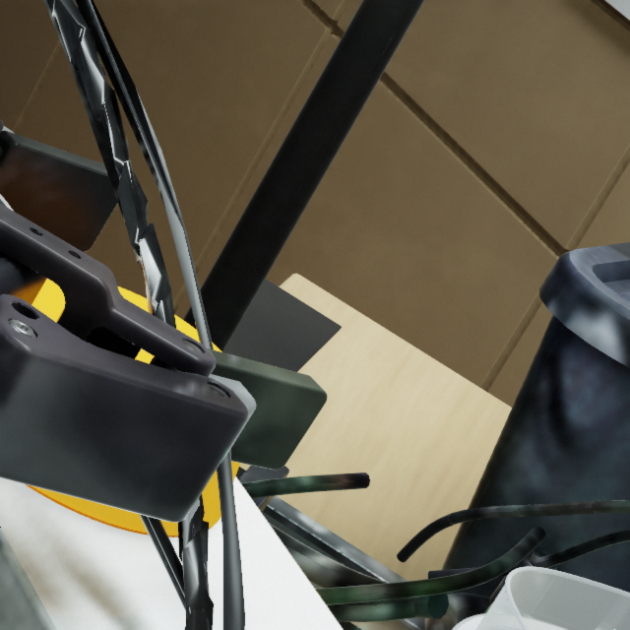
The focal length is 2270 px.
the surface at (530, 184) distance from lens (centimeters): 198.2
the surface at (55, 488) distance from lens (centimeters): 42.9
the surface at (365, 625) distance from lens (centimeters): 94.8
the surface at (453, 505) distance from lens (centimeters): 117.8
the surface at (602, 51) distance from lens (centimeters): 194.8
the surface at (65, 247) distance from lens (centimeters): 45.9
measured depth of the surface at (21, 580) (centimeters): 46.8
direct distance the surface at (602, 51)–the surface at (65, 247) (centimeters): 153.3
